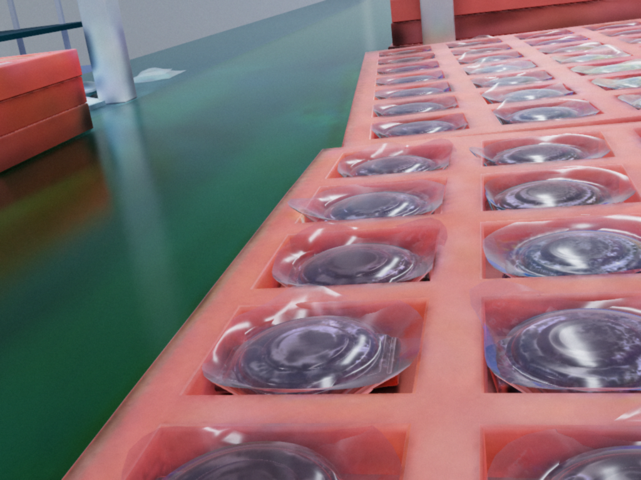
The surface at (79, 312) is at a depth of 34.6 centimeters.
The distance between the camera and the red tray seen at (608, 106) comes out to 48.4 centimeters.
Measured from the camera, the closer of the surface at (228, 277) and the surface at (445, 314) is the surface at (445, 314).
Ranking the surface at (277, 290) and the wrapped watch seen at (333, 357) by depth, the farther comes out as the surface at (277, 290).
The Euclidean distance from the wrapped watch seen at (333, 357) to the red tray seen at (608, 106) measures 34.1 centimeters.
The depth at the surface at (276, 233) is 33.0 centimeters.
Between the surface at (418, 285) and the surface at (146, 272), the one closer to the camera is the surface at (418, 285).
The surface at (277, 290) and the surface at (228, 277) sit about 2.7 centimeters from each other.
